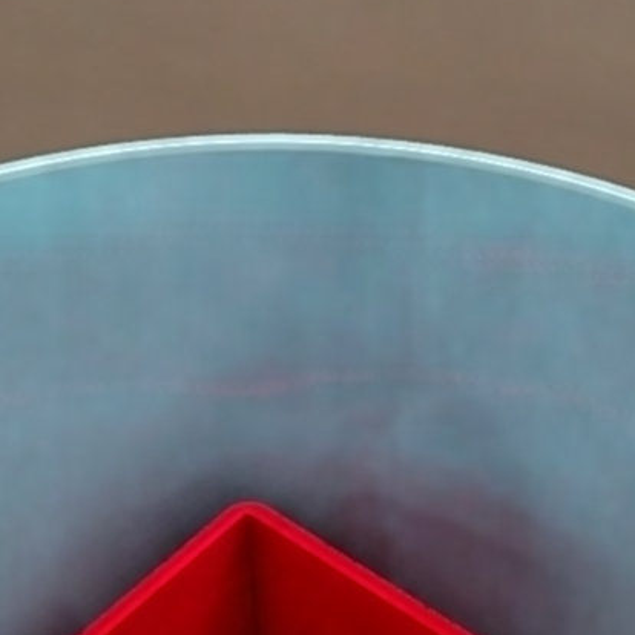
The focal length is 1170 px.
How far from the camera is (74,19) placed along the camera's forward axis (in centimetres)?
28.0

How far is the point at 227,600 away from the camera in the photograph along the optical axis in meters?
0.081

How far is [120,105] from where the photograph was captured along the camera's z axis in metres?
0.247

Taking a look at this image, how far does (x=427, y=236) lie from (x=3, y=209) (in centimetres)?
2.6

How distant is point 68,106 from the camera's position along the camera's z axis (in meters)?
0.247

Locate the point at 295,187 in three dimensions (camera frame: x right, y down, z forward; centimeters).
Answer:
(-0.1, -0.8, 7.4)

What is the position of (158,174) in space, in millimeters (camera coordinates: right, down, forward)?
(-10, -9, 73)

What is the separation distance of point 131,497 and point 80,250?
2.0 centimetres

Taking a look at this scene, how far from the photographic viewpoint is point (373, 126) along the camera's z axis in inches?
9.43

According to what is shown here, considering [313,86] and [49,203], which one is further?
[313,86]

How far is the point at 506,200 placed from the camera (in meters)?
0.071

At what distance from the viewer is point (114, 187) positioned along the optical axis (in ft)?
0.238

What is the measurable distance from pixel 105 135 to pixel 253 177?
0.559 ft

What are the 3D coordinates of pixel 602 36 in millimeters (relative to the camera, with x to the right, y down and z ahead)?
(65, -64, 272)

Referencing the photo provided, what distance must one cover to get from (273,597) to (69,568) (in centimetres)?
1.6

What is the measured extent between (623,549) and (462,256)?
2.3 centimetres

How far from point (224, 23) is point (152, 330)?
0.212m

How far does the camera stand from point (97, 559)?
8.6cm

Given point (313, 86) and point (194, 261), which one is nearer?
point (194, 261)

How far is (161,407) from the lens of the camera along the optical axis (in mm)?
81
